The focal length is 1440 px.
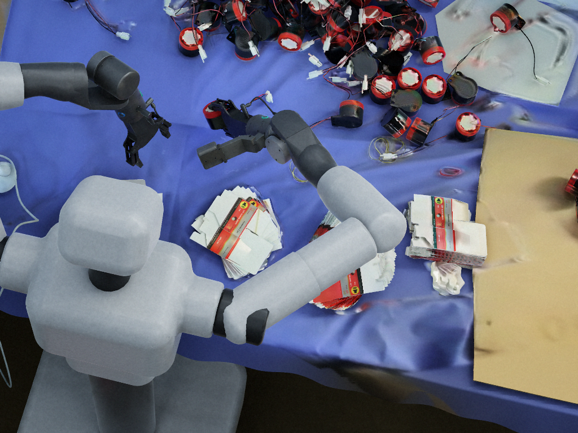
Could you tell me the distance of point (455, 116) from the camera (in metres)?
3.134

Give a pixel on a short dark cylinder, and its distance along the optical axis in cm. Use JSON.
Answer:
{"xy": [407, 100], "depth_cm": 309.0}

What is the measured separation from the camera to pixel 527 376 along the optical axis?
113.65 inches

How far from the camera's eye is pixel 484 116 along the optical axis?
3138 mm

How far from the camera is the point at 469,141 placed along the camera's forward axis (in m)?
3.107

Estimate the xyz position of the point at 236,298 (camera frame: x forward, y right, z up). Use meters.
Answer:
(2.455, -0.089, -0.140)

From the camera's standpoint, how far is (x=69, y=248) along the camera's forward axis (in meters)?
2.263

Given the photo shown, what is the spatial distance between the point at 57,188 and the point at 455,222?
2.730 feet

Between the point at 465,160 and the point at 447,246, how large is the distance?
0.245 m

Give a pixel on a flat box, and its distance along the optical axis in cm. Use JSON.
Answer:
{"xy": [226, 239], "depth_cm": 295.9}

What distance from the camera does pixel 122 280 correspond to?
7.892ft

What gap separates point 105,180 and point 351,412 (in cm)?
147.7

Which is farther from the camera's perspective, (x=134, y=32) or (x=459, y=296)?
(x=134, y=32)

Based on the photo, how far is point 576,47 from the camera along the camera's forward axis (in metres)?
3.215

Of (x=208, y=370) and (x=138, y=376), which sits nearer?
(x=138, y=376)

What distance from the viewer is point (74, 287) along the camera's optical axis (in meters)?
2.413

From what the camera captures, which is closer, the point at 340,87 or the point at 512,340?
the point at 512,340

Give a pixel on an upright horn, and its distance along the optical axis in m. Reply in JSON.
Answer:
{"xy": [468, 129], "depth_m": 3.076}

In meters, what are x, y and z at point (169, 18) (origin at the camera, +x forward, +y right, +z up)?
(3.180, -0.264, 0.439)

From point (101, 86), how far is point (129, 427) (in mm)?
860
